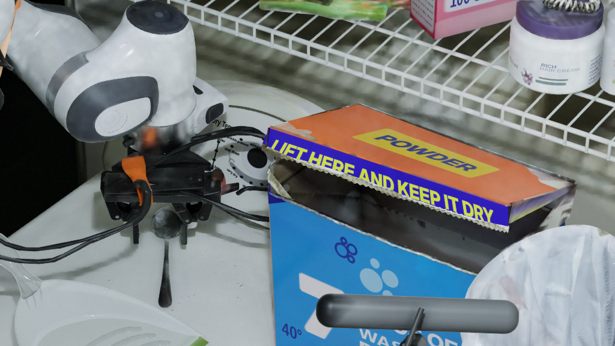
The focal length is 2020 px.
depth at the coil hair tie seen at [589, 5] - 7.3 ft
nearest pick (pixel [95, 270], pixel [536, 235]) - pixel [536, 235]
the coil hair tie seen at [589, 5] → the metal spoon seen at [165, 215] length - 2.1 ft
